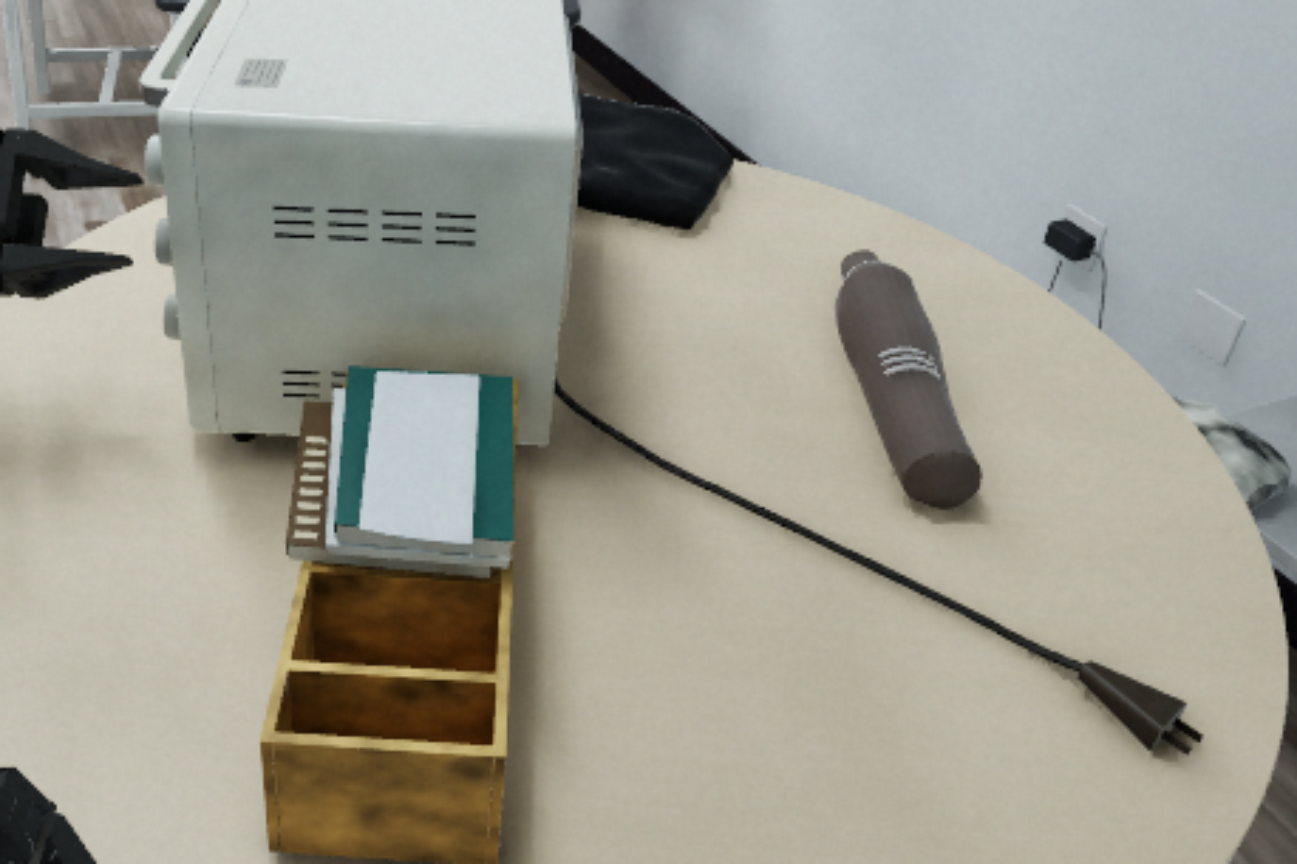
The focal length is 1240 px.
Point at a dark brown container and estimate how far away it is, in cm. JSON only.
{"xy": [901, 366], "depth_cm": 95.1}
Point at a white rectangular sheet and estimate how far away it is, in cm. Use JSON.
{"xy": [420, 434], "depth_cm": 74.8}
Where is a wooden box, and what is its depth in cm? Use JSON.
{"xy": [397, 780], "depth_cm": 61.3}
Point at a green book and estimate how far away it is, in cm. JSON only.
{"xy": [496, 542], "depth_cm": 67.9}
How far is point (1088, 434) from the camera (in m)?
0.984
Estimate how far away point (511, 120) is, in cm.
77.8
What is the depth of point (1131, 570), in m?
0.856
